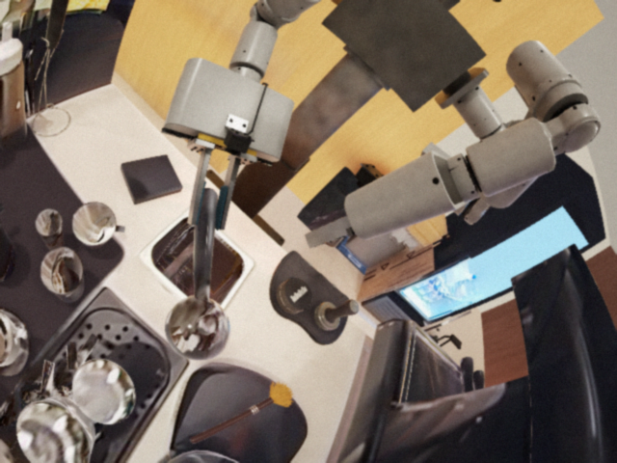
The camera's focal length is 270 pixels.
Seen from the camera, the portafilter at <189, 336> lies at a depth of 22.6cm.
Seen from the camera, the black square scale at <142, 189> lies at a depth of 39.9cm.
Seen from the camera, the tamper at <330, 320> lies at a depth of 51.6cm.
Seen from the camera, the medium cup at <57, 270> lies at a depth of 24.3cm.
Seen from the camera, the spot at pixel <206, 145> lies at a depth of 27.7cm.
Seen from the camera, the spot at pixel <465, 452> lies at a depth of 21.9cm.
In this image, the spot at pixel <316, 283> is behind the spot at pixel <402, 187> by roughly 39.0cm.
